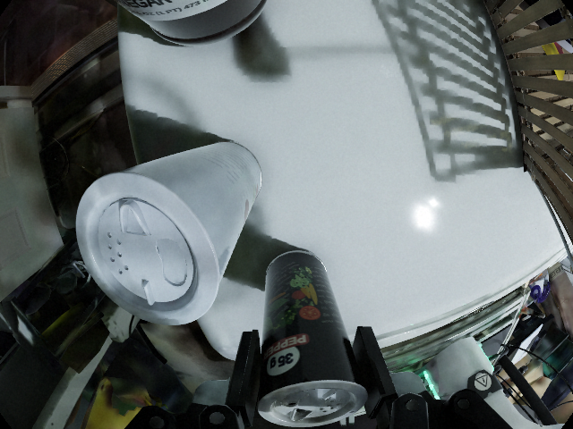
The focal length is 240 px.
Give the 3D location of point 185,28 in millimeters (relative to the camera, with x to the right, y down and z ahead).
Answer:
(-43, -79, 74)

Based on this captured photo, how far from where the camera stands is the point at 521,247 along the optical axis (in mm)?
162

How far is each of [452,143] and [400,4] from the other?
0.098 metres

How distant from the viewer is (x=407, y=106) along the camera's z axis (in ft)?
0.397

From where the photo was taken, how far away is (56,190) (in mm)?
991

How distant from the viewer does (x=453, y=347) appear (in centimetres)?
33.7

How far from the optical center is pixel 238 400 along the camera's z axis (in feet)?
0.190

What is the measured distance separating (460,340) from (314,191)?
1.534ft

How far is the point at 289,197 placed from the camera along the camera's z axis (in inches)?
5.41

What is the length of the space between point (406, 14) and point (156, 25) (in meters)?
0.142

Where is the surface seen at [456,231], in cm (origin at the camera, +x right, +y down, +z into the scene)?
(12.9, 1.3, 15.1)

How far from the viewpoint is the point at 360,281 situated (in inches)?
6.27

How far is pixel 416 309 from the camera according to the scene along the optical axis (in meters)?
0.171

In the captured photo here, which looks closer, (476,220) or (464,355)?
(476,220)

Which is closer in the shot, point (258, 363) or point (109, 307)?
point (258, 363)

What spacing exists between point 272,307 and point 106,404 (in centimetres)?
169.8

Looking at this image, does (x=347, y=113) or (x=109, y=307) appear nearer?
(x=347, y=113)
